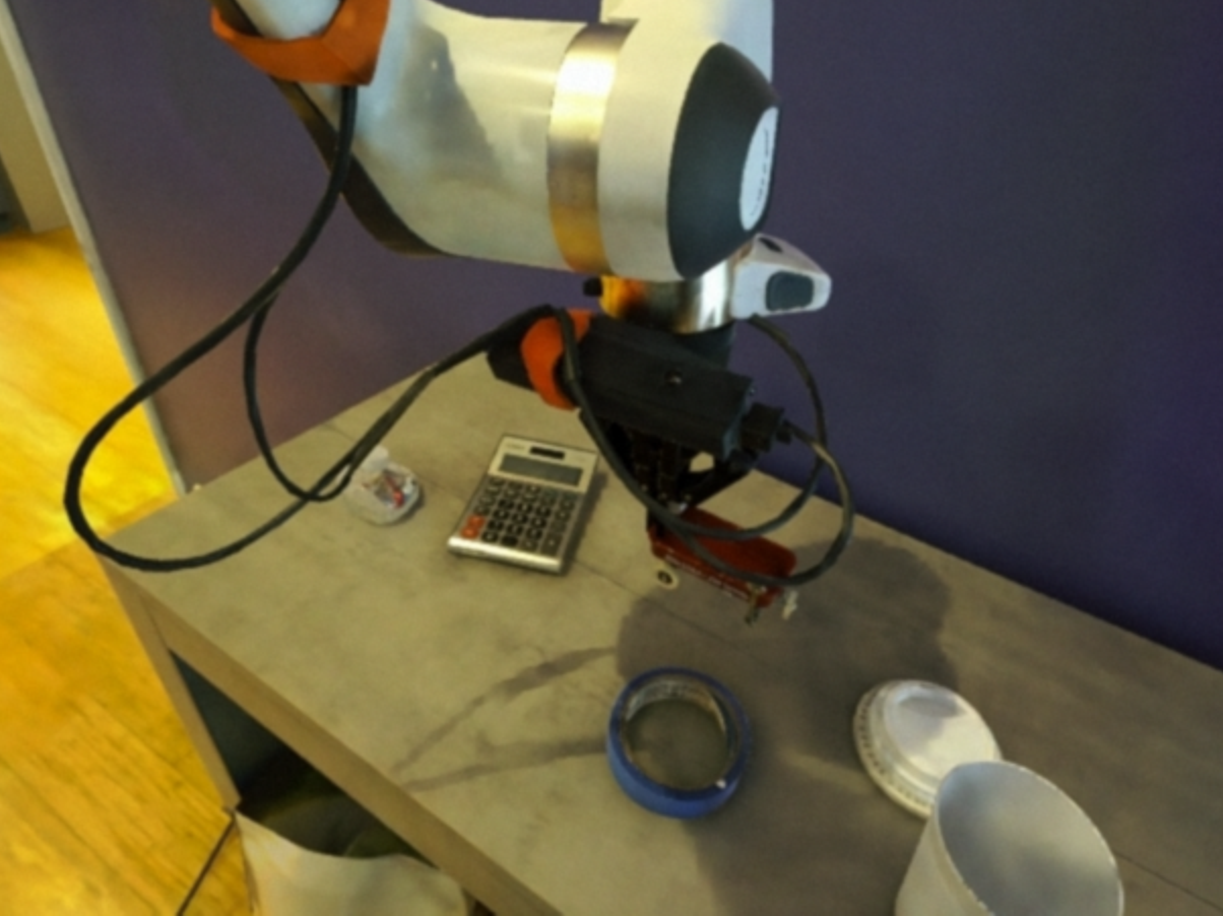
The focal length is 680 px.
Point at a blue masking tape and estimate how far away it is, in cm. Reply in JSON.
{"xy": [655, 685], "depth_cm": 48.3}
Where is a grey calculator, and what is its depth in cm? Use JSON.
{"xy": [506, 529], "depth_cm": 59.8}
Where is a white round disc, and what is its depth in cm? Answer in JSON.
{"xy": [925, 813], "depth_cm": 44.1}
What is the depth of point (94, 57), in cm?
98.7
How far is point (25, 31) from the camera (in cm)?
104.0
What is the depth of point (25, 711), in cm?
118.4
